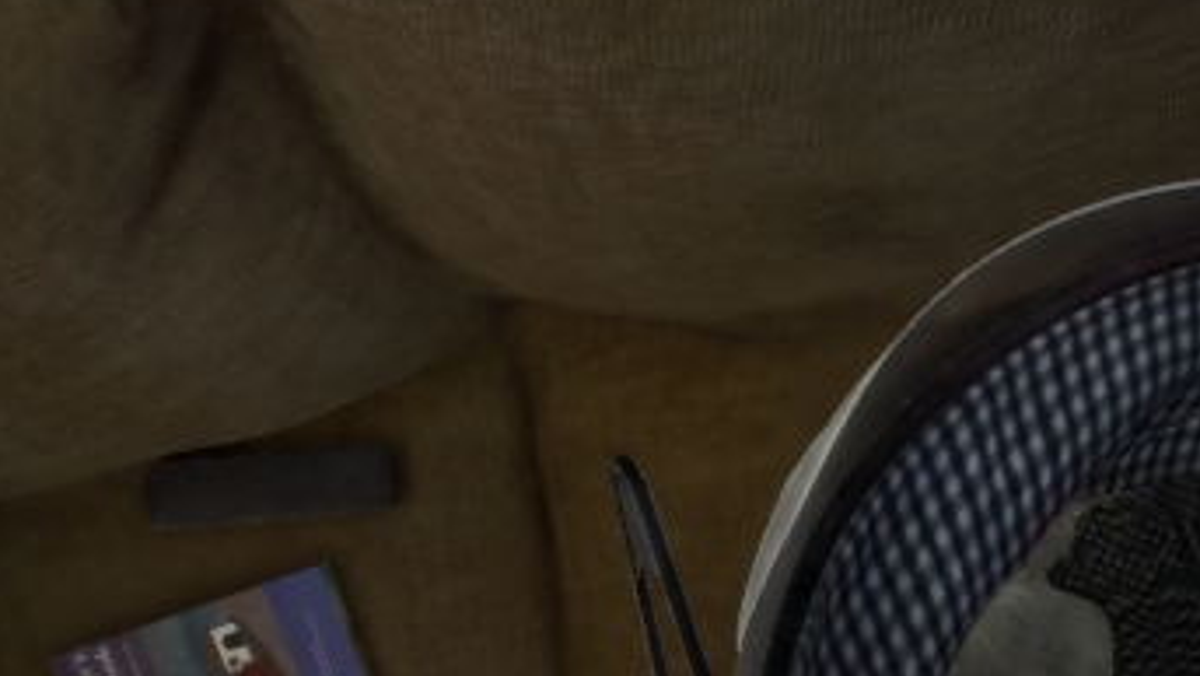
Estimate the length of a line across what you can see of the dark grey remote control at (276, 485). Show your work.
True size ≈ 18.0 cm
Opposite edges: (143, 498), (395, 475)
Size in the image = √((395 - 143)² + (498 - 475)²) = 253 px
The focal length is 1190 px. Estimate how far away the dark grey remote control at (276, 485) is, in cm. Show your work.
Depth = focal length · true size / size in the image = 1190 · 18.0 / 253 = 84.7 cm
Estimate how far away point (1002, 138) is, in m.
0.458
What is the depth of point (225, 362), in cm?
62.6
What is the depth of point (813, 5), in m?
0.389
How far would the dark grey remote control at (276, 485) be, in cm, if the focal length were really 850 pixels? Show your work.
Depth = focal length · true size / size in the image = 850 · 18.0 / 253 = 60.5 cm
